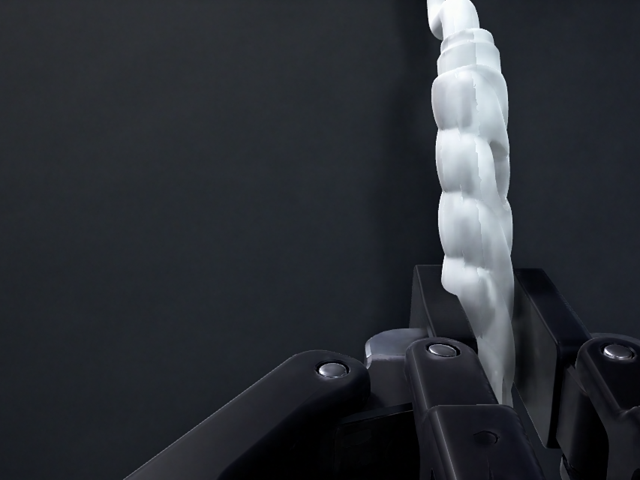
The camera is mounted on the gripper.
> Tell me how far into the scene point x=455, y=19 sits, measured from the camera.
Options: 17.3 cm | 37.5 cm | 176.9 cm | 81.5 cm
17.3 cm
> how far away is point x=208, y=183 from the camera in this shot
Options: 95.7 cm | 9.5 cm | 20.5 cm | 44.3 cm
20.5 cm
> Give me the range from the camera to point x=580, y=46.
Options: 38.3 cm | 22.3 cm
22.3 cm
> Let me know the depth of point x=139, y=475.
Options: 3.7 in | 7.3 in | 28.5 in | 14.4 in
3.7 in
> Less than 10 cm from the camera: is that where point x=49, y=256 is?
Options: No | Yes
No
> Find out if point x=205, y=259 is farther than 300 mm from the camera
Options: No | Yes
No
